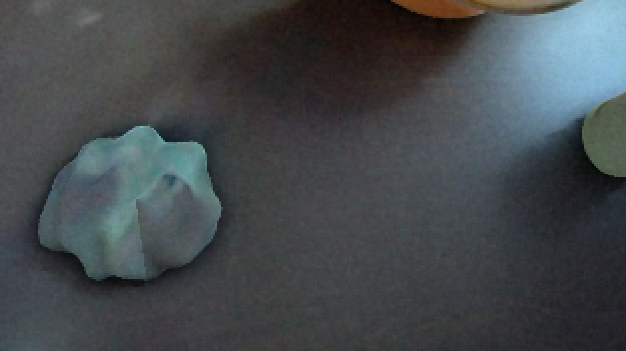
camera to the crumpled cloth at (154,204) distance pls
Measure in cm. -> about 48.6 cm
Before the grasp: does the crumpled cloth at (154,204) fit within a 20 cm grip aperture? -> yes
